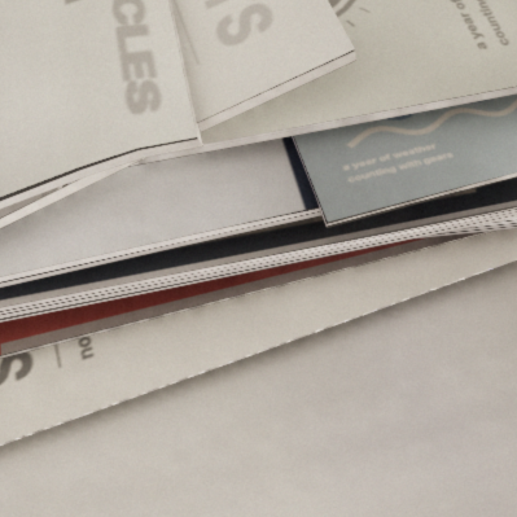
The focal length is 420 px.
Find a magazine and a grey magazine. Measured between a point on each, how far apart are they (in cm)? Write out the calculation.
Magazine: at (90, 363), depth: about 17.8 cm
Grey magazine: at (288, 26), depth: about 13.2 cm
Offset in the image plane: about 14.6 cm
Depth offset = 17.8 - 13.2 = 4.6 cm
Total distance = sqrt(offset in the image plane^2 + depth offset^2) = sqrt(14.6^2 + 4.6^2) = 15.3 cm
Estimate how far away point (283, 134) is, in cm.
16.9
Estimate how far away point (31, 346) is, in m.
0.174
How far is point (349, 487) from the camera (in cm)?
18.1
